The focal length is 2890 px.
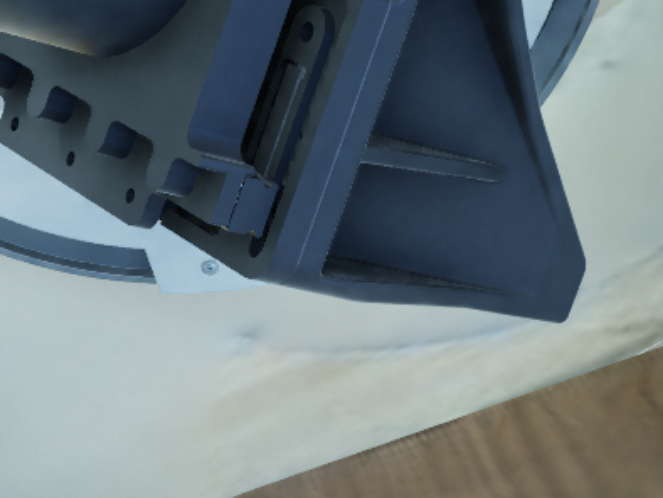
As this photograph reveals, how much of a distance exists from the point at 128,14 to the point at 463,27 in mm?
61

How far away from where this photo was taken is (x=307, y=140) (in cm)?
44.6

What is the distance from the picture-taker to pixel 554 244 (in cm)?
50.7

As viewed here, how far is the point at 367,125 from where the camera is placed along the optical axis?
1.476 ft

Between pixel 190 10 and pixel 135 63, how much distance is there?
15 millimetres

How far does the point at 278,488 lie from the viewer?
892 mm

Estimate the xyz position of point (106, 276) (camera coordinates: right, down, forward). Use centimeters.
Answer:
(-6.3, 0.8, 81.2)

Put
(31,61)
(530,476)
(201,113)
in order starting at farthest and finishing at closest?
(530,476), (31,61), (201,113)

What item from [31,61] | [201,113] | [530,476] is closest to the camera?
[201,113]

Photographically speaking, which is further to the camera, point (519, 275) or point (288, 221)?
point (519, 275)

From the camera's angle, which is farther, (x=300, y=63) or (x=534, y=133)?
(x=534, y=133)

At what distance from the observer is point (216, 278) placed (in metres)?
0.809

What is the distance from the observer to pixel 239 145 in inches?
17.64

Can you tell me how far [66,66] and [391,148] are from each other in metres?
0.056

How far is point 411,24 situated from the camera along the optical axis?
1.545ft

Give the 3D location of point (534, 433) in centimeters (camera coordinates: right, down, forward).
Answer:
(6.2, 5.6, 87.7)

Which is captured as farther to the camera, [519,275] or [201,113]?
[519,275]

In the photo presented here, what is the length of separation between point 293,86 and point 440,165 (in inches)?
1.38

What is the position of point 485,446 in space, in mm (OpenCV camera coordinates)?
(47, 60, 879)

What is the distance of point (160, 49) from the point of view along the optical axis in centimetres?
45.2

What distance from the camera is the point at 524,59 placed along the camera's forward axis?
18.88 inches
